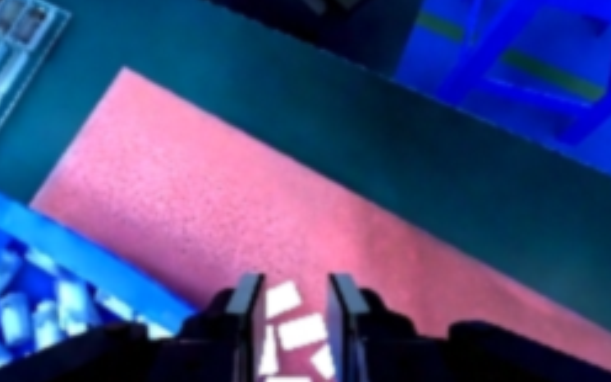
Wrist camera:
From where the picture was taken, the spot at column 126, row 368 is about 8.4 cm away.
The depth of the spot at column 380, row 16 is 38.7 cm.
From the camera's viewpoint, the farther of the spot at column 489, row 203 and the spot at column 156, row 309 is the spot at column 489, row 203.
